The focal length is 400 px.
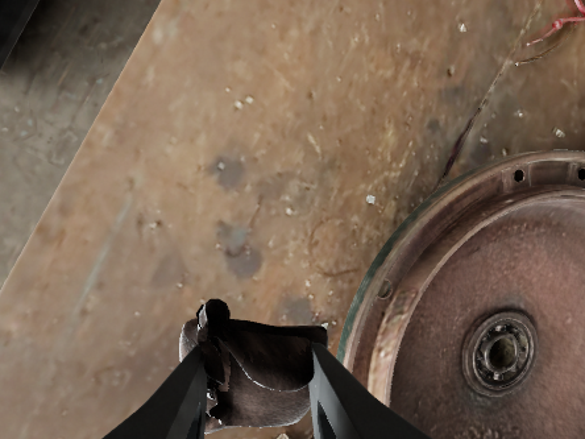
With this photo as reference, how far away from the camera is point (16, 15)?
470 millimetres

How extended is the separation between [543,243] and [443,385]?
8.6cm

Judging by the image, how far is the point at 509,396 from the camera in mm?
226

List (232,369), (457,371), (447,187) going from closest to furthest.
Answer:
(232,369) < (447,187) < (457,371)

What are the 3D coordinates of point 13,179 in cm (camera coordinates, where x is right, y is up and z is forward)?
(-41.1, 5.8, 56.7)

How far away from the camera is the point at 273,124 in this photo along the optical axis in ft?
0.582

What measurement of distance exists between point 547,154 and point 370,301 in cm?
9.9

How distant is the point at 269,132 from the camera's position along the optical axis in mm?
177

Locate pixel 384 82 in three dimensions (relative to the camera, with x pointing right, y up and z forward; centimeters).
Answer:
(4.3, 6.5, 19.5)

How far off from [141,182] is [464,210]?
0.445 ft

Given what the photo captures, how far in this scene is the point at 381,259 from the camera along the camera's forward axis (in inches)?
6.54

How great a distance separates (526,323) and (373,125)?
5.18 inches

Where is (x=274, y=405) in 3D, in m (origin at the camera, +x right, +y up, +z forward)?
(-0.006, -0.057, 0.125)

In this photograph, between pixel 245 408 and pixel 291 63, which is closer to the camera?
pixel 245 408

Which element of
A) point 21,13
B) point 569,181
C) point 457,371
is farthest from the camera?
point 21,13

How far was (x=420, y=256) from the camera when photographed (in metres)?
0.173

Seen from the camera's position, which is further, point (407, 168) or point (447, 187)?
point (407, 168)

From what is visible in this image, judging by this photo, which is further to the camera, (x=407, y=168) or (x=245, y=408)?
(x=407, y=168)

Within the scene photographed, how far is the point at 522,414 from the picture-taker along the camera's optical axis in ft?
0.742

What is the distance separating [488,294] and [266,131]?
13.8 cm

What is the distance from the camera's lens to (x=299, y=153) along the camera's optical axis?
0.184 metres

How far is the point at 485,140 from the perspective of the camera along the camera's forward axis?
22.4 centimetres

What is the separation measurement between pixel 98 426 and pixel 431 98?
215 mm
